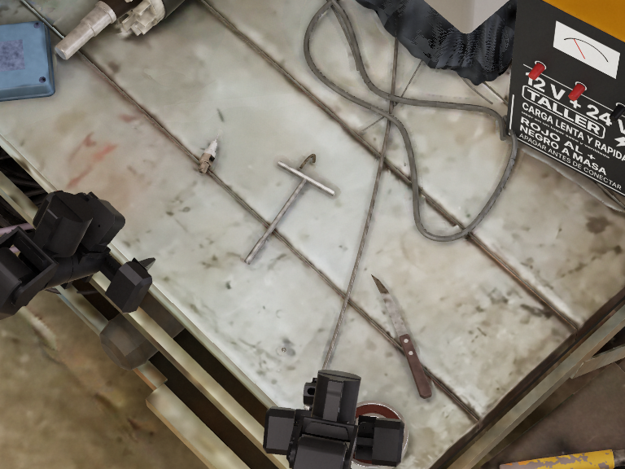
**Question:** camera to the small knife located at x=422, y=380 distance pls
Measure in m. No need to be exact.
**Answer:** 3.3

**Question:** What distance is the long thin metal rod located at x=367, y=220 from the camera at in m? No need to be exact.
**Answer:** 3.5

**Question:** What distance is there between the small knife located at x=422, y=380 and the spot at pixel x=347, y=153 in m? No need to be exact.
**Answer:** 0.4

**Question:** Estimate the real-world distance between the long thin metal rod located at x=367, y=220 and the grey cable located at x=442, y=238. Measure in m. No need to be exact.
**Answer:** 0.1

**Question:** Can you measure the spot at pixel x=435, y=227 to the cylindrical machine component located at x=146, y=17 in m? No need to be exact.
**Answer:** 0.5

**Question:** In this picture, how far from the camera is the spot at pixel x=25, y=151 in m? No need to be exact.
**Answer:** 3.5

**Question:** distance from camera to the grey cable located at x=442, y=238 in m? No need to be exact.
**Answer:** 3.5

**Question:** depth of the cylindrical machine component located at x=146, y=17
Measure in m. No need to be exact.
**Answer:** 3.6

